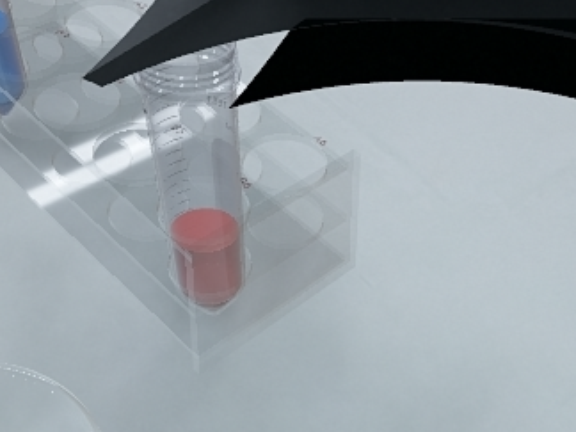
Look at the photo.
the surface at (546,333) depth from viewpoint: 31.6 centimeters
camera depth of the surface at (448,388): 29.7 centimeters
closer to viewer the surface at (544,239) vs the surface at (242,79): the surface at (544,239)
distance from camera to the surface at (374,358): 30.7 centimeters
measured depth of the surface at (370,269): 34.1 centimeters
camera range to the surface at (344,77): 1.8 centimeters
